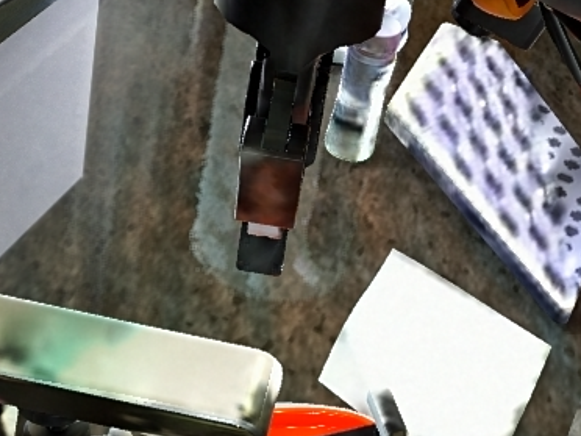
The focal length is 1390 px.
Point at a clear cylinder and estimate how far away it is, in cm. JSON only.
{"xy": [353, 125], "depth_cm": 128.0}
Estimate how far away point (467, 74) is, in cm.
142.8
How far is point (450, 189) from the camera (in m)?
1.28
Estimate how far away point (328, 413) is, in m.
0.92
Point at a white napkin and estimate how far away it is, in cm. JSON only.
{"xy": [447, 333], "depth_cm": 114.3}
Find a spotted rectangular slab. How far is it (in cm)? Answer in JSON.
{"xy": [464, 127], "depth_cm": 135.0}
